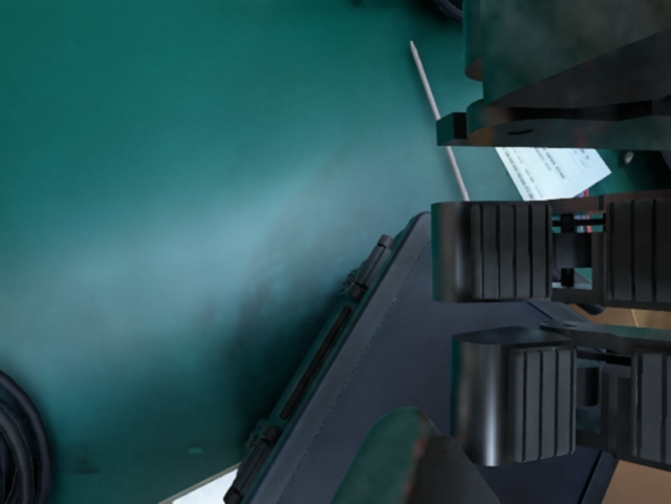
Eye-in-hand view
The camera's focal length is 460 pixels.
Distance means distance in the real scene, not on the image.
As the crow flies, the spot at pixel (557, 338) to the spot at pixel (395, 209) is 23.2 cm.
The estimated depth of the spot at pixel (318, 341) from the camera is 27.9 cm.
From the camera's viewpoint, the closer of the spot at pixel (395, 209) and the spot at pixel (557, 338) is the spot at pixel (557, 338).
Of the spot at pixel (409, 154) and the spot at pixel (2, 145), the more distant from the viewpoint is the spot at pixel (409, 154).
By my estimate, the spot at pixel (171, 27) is 30.3 cm from the camera.
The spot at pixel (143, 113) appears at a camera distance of 29.0 cm.
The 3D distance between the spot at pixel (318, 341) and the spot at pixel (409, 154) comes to 14.8 cm.
